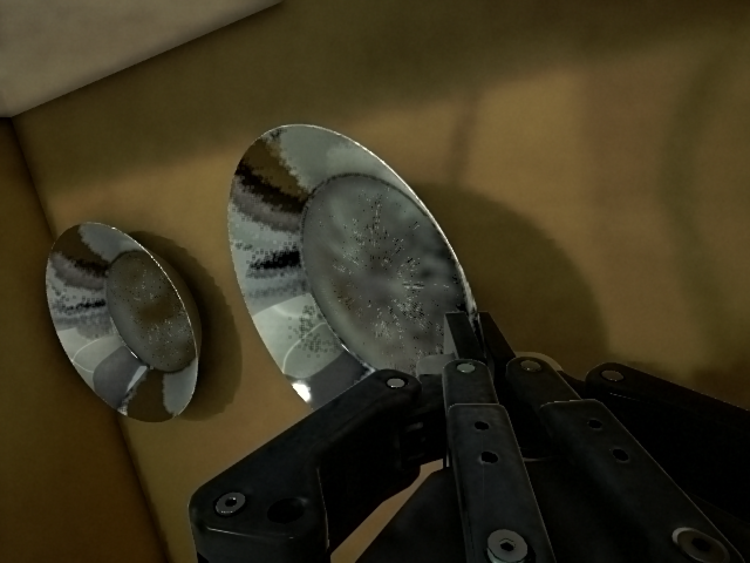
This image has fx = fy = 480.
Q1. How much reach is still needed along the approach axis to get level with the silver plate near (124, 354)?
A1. Approx. 0.156 m.

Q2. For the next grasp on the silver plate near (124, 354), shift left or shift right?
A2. Left.

